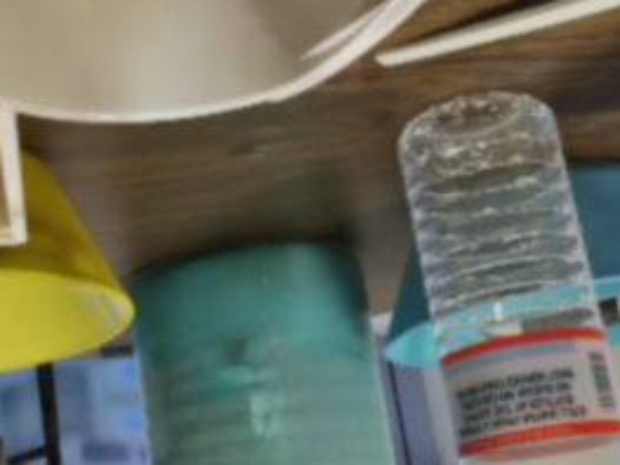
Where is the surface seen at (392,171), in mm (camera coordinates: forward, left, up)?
(588, -37, 28)

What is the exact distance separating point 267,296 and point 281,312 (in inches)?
0.43

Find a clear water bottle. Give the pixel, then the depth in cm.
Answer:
(496,218), 49.2 cm

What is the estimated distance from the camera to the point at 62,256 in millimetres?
438

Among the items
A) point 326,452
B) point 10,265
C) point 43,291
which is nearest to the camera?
point 10,265

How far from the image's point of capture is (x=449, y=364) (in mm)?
496

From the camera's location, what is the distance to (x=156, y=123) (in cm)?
48.9

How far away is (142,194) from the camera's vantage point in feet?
1.852

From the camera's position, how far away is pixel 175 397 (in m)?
0.640

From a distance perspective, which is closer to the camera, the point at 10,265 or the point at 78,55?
the point at 78,55

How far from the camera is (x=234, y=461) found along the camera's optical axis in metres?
0.618

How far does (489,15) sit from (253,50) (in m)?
0.241

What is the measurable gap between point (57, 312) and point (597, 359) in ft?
0.725

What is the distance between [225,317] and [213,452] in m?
0.067

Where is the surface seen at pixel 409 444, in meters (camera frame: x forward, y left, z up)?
(1.964, -0.148, -0.322)

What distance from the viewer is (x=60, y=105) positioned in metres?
0.212

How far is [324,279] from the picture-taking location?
658mm

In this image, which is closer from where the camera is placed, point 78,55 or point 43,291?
point 78,55
